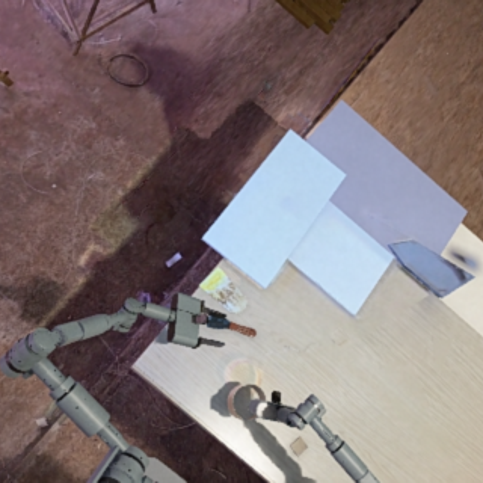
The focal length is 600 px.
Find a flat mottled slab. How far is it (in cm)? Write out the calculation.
Position in the image: (228, 292)
Opposite edges: (208, 275), (242, 309)
Size in the image = sqrt((242 - 208)^2 + (309 - 275)^2) = 48 px
Real size ≈ 17.1 cm
Distance = focal length * real size / size in the image = 600 * 17.1 / 48 = 213.8 cm
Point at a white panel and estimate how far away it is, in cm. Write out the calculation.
Position in the image: (347, 260)
Opposite edges: (308, 229), (374, 285)
Size in the image = sqrt((374 - 308)^2 + (285 - 229)^2) = 87 px
Real size ≈ 33.1 cm
Distance = focal length * real size / size in the image = 600 * 33.1 / 87 = 228.3 cm
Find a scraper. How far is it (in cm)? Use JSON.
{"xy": [219, 322], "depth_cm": 207.6}
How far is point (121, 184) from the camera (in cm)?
323.3
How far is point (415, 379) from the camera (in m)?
2.255
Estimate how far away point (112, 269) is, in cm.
308.8
